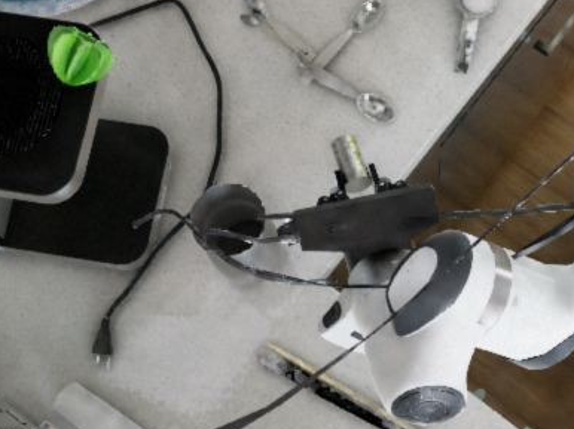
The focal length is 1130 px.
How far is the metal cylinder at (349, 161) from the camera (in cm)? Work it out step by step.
Real size ≈ 6.8 cm
Edges: (340, 135), (360, 191)
Size in the image = √((360 - 340)² + (191 - 135)²) = 59 px
Depth = focal length × real size / size in the image = 1130 × 6.8 / 59 = 130.2 cm
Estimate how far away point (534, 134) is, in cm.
232.8
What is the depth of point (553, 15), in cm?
168.3
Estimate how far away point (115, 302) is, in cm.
133.0
